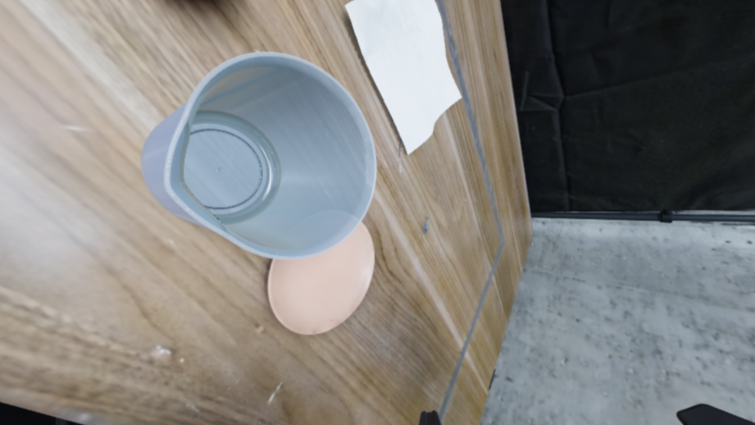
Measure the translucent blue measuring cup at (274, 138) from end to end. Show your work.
Physical span ≈ 7.1 cm
Edges: (226, 238), (311, 63)
Span in the image = √((311 − 226)² + (238 − 63)²) = 195 px
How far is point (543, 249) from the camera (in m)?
0.836
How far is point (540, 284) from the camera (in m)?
0.749
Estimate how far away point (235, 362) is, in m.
0.171
